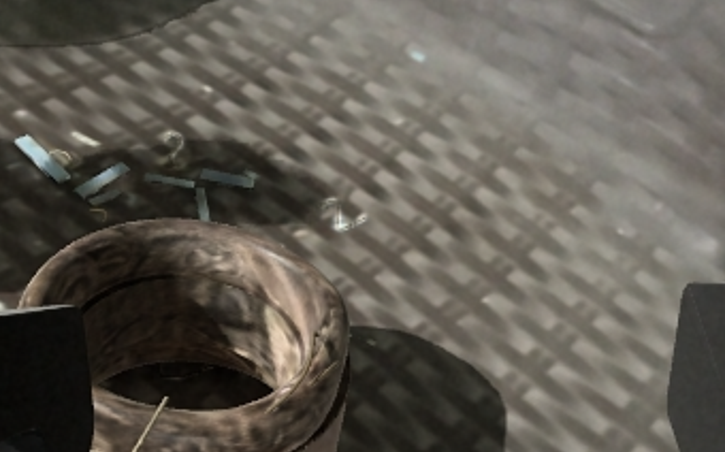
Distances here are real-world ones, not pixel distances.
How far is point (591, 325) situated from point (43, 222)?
0.23 meters

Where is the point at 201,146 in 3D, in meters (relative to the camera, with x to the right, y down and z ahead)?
(-0.075, -0.037, 0.432)

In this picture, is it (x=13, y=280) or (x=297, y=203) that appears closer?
(x=13, y=280)

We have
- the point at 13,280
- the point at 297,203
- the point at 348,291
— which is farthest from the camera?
the point at 297,203

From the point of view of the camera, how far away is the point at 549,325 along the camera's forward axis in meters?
0.37

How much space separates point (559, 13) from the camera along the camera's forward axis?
1.424 ft

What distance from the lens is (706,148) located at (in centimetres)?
40.4

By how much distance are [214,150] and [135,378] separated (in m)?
0.14

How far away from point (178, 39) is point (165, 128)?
6.1 cm

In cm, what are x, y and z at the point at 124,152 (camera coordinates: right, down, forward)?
(-10.7, -3.3, 41.7)

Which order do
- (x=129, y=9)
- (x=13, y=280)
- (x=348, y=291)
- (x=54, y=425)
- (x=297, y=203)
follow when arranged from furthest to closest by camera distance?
(x=129, y=9), (x=297, y=203), (x=348, y=291), (x=13, y=280), (x=54, y=425)

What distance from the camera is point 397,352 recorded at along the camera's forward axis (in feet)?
1.18

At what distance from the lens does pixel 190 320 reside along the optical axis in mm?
319

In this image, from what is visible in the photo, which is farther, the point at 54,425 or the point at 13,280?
the point at 13,280

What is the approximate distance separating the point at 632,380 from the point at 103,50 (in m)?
0.29

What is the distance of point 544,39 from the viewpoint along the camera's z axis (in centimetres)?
44.3

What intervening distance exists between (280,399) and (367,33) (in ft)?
0.93

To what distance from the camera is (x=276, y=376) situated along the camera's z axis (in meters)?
0.31

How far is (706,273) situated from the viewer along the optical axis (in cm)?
38.5

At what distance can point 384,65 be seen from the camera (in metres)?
0.48

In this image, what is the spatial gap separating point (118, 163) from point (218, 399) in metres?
0.14

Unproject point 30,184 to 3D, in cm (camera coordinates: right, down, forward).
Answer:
(-13.9, -1.7, 38.7)
